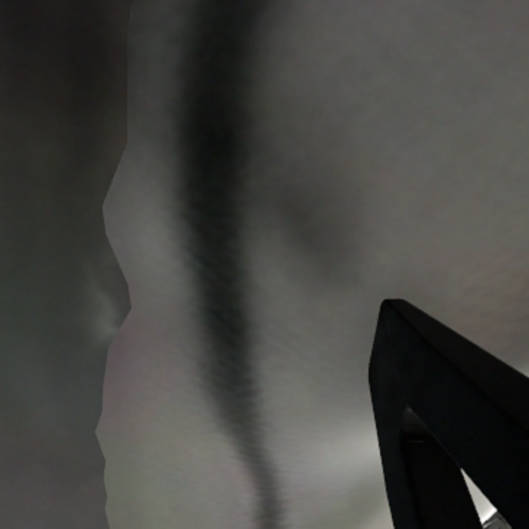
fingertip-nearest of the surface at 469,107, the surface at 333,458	surface at 469,107
